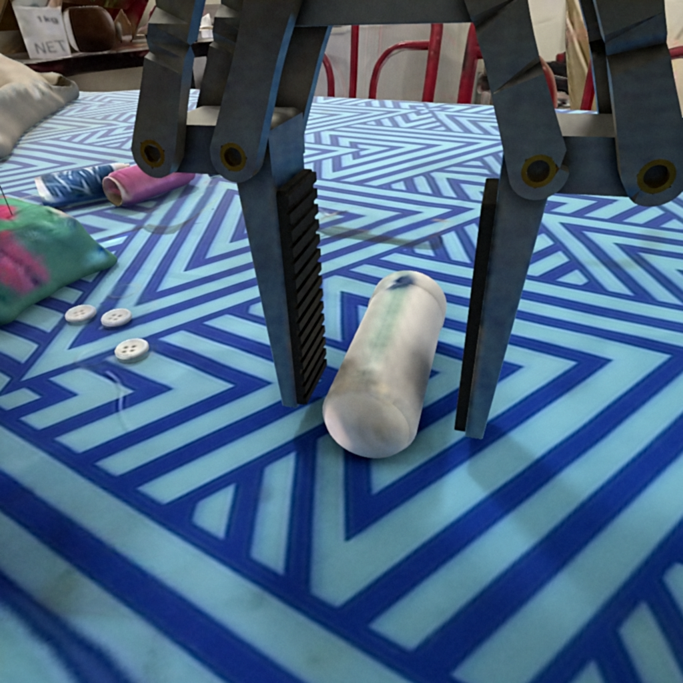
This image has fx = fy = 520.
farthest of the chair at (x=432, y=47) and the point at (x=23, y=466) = the chair at (x=432, y=47)
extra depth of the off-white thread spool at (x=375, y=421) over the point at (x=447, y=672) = 0.04 m
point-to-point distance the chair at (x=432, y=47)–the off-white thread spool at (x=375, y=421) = 1.10 m
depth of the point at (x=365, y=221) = 0.30 m
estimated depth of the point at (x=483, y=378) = 0.13 m
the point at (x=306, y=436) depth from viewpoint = 0.15 m
